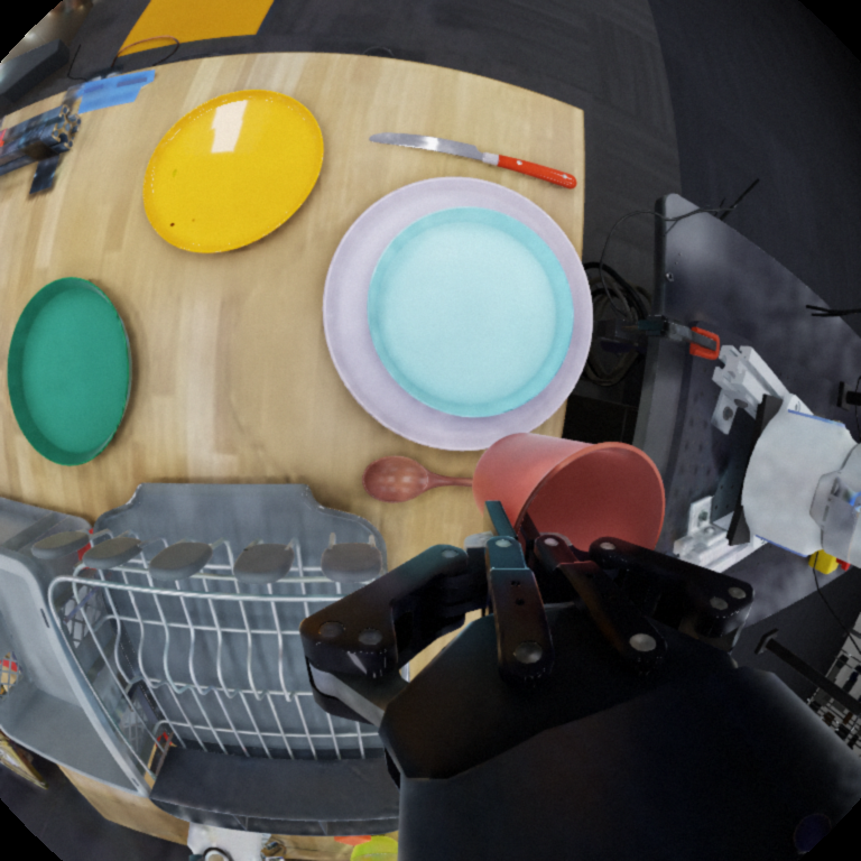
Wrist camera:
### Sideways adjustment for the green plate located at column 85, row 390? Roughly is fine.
Left by 0.37 m

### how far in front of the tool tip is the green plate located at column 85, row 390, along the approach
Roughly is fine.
Approximately 0.13 m

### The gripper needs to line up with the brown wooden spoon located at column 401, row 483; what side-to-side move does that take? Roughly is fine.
Left by 0.06 m

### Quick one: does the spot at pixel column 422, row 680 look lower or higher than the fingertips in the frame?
Lower

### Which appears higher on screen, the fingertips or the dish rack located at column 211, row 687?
The fingertips

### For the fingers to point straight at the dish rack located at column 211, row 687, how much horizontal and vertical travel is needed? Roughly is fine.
Left by 0.26 m / down by 0.25 m

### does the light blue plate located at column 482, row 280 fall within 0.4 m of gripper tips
Yes

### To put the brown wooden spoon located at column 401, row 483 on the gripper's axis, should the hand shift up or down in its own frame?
Down

